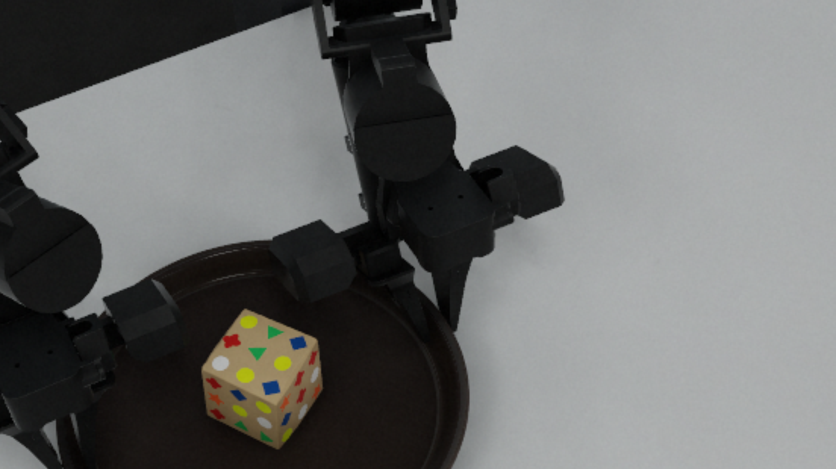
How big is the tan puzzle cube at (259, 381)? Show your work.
Physical span ≈ 7.6 cm
Opposite edges: (236, 429), (288, 327)
Span in the image = √((288 − 236)² + (429 − 327)²) = 114 px
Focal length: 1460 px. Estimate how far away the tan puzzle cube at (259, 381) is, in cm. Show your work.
Depth = focal length × physical span ÷ span in the image = 1460 × 7.6 ÷ 114 = 97.3 cm
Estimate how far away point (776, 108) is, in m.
1.10
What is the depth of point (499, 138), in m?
1.11
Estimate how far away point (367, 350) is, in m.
0.99
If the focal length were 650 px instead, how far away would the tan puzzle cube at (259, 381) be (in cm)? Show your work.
Depth = focal length × physical span ÷ span in the image = 650 × 7.6 ÷ 114 = 43.3 cm
